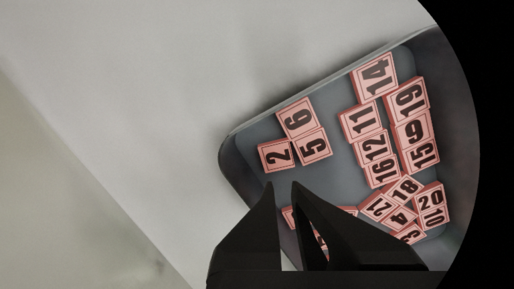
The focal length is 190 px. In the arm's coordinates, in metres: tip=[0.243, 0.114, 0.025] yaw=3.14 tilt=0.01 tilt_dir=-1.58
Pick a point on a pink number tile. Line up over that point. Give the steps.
Pink number tile: at (279, 150)
Where the gripper would land: (274, 154)
Offset right in the picture ≈ 0.004 m
Offset up in the picture ≈ 0.004 m
Picture right, in the arm's axes = (cos(yaw), sin(yaw)) = (cos(3.14), sin(3.14)) = (-1.000, 0.002)
Picture up, in the arm's axes = (-sin(yaw), cos(yaw)) = (-0.002, -1.000)
Move = offset right · picture right + offset up · picture up = 0.004 · (-1.000, 0.002) + 0.004 · (-0.002, -1.000) = (-0.004, -0.004) m
New position = tip + move = (0.243, 0.114) + (-0.004, -0.004) = (0.239, 0.110) m
Distance to move = √((-0.004)² + (-0.004)²) = 0.006 m
Lined up already (within 0.02 m)? 0.006 < 0.02, so yes
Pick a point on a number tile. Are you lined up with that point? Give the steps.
Number tile: at (312, 152)
Where the gripper would land: (274, 154)
Offset right in the picture ≈ 0.035 m
Offset up in the picture ≈ 0.002 m
Picture right, in the arm's axes = (cos(yaw), sin(yaw)) = (cos(3.14), sin(3.14)) = (-1.000, 0.002)
Picture up, in the arm's axes = (-sin(yaw), cos(yaw)) = (-0.002, -1.000)
Move = offset right · picture right + offset up · picture up = 0.035 · (-1.000, 0.002) + 0.002 · (-0.002, -1.000) = (-0.035, -0.002) m
New position = tip + move = (0.243, 0.114) + (-0.035, -0.002) = (0.208, 0.112) m
Distance to move = √((-0.035)² + (-0.002)²) = 0.035 m
Lined up (within 0.02 m)? 0.035 ≥ 0.02, so no
